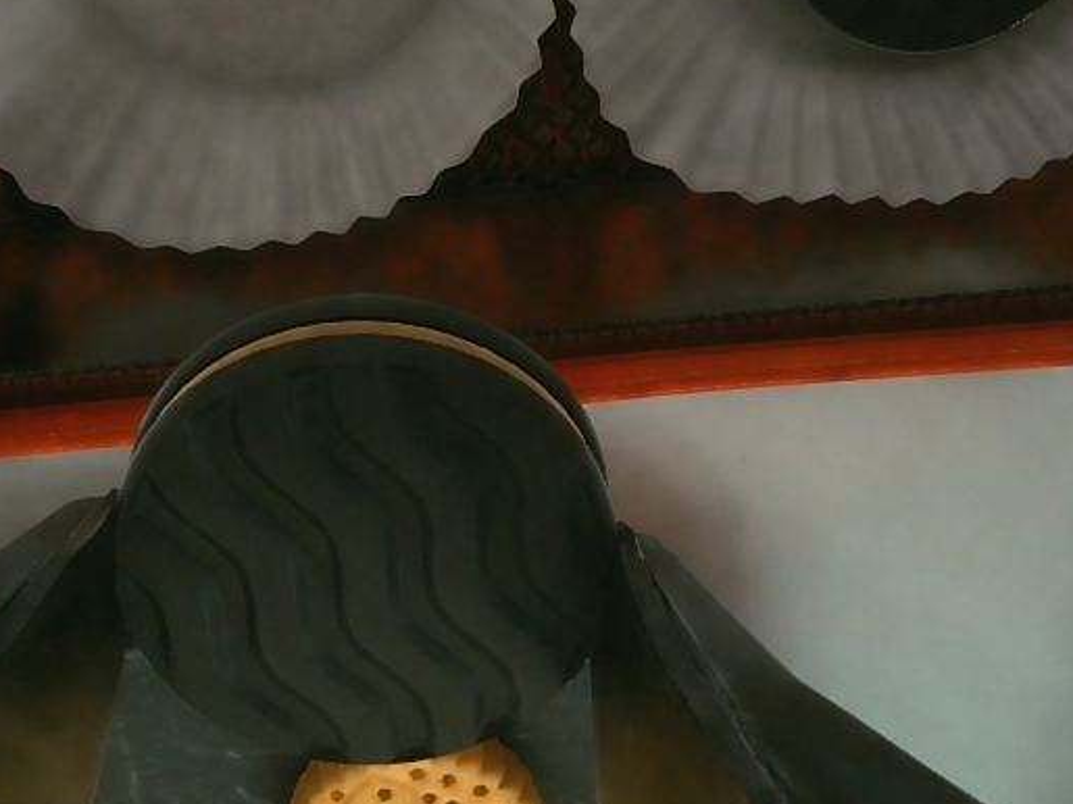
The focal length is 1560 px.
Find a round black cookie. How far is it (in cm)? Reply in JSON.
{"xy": [342, 623], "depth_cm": 14.3}
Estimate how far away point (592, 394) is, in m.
0.19
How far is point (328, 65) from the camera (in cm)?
22.9
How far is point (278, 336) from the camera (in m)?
0.14
